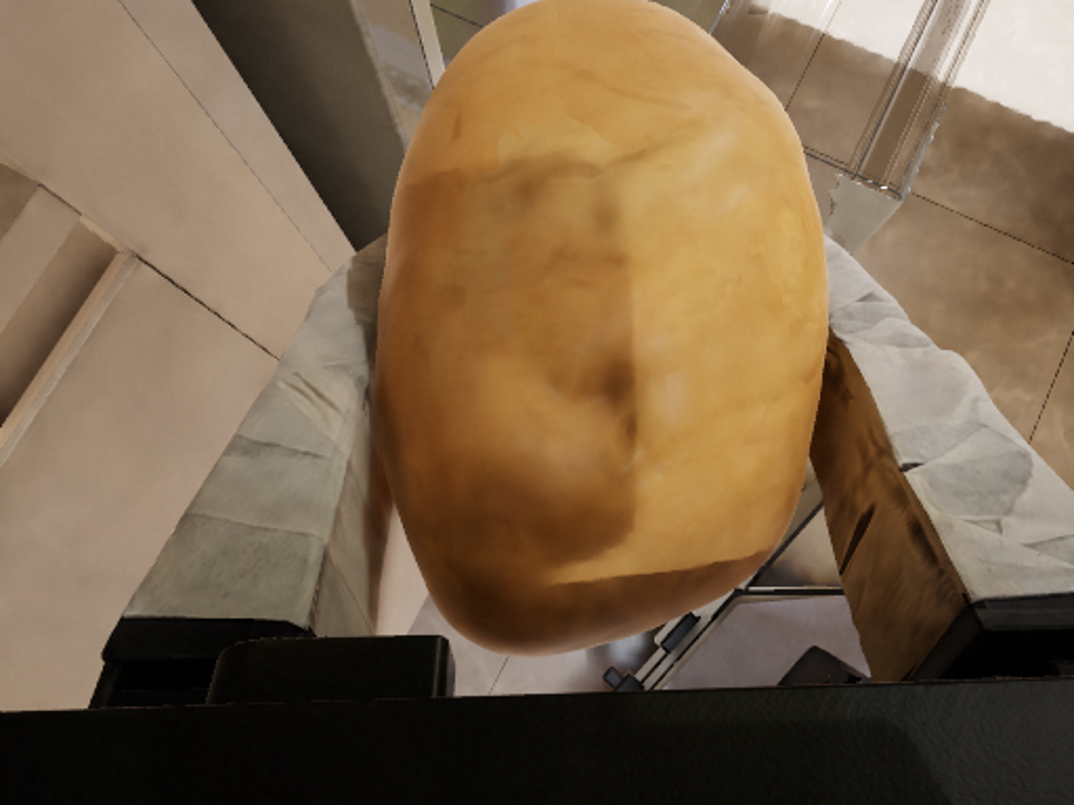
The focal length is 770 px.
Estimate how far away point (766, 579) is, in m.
1.231
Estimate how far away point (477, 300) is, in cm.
8.3
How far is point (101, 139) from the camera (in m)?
0.210
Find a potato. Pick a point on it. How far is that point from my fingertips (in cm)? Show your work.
Where the fingertips would meet: at (586, 269), depth ≈ 12.1 cm
Potato: at (642, 386), depth ≈ 7.9 cm
Ahead = object depth - fingertip depth = 7.9 - 12.1 = -4.2 cm
Right of the fingertips ≈ 0.3 cm
Down from the fingertips ≈ 1.9 cm
Distance = sqrt(ahead^2 + right^2 + down^2) = sqrt((-4.2)^2 + 0.3^2 + 1.9^2) = 4.6 cm
